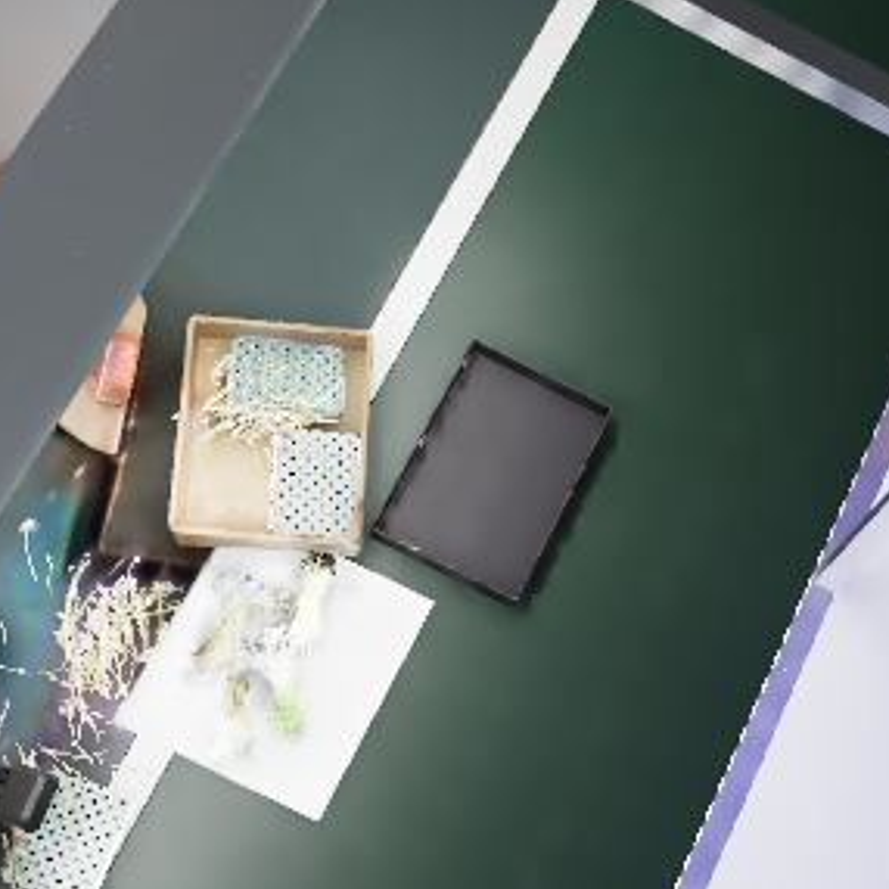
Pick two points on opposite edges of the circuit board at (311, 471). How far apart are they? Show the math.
Actual size ≈ 12.6 cm
Edge pixels: (308, 534), (314, 432)
Size in the image = √((314 - 308)² + (534 - 432)²) = 102 px
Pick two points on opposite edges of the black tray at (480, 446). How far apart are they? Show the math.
Actual size ≈ 19.4 cm
Edge pixels: (419, 436), (565, 509)
Size in the image = √((565 - 419)² + (509 - 436)²) = 163 px
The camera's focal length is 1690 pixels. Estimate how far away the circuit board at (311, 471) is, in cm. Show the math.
Depth = focal length · actual size / size in the image = 1690 · 12.6 / 102 = 208.8 cm
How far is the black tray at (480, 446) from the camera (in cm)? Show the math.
Depth = focal length · actual size / size in the image = 1690 · 19.4 / 163 = 201.1 cm
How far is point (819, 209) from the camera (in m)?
2.239
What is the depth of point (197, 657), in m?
1.891
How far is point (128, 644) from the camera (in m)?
1.895
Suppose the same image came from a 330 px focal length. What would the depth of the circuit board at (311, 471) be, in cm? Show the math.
Depth = focal length · actual size / size in the image = 330 · 12.6 / 102 = 40.8 cm
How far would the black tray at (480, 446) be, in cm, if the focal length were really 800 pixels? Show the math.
Depth = focal length · actual size / size in the image = 800 · 19.4 / 163 = 95.2 cm
